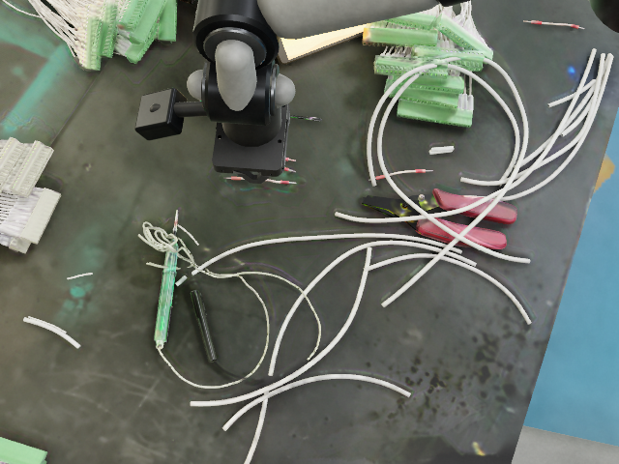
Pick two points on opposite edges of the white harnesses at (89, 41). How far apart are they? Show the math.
True size ≈ 7.9 cm
Edges: (89, 3), (89, 70)
Apparent size = 70 - 3 = 67 px
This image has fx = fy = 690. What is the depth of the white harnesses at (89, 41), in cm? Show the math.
Distance from the camera = focal length × true size / apparent size = 690 × 7.9 / 67 = 81.4 cm
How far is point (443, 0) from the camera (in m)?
0.444
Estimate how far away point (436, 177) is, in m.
0.787
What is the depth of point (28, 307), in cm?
72.0
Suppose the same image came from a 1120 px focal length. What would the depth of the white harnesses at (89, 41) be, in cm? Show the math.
Distance from the camera = focal length × true size / apparent size = 1120 × 7.9 / 67 = 132.1 cm
